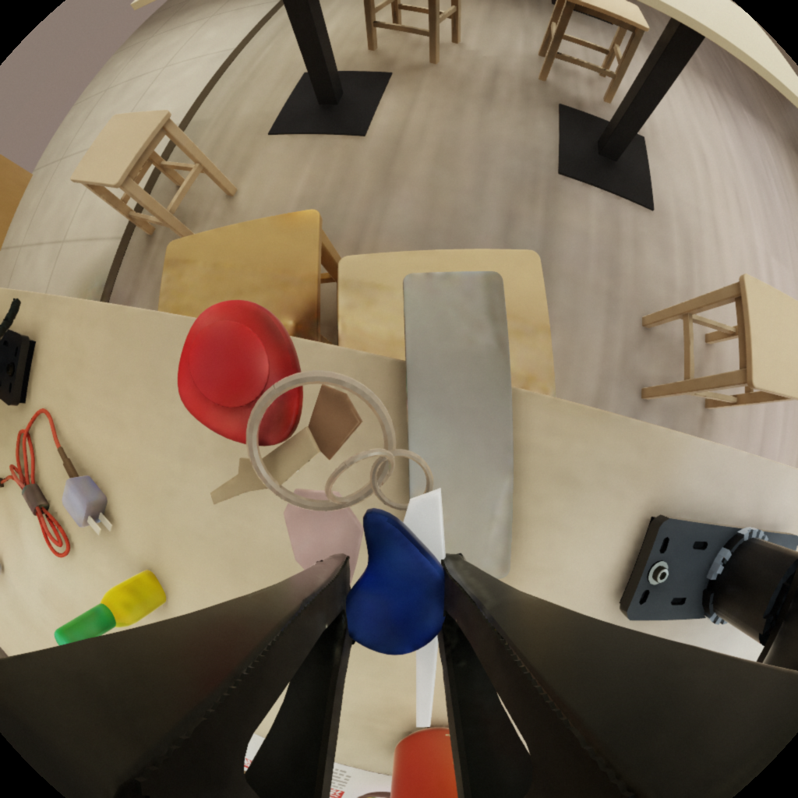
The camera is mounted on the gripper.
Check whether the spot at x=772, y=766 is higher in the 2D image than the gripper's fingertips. No.
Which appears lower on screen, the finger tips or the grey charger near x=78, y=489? The finger tips.
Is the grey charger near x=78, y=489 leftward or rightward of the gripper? Left.
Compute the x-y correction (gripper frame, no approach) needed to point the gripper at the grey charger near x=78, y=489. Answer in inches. 9.4 inches left, 1.6 inches down.
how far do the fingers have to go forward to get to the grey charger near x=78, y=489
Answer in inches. 4.2 inches.
